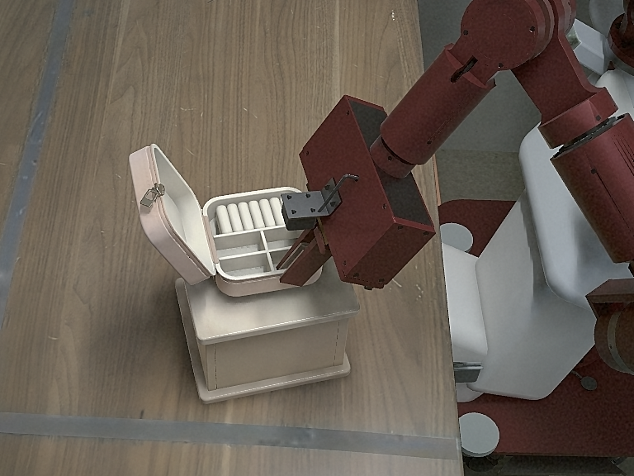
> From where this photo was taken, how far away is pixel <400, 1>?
1374 millimetres
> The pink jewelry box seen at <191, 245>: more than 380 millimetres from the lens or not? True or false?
true
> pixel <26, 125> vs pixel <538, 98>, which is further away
pixel <26, 125>
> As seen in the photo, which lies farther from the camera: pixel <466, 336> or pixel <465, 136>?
pixel <465, 136>
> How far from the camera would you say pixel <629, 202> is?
720 millimetres
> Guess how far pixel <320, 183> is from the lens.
831 millimetres
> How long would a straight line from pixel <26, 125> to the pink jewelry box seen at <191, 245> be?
401 millimetres
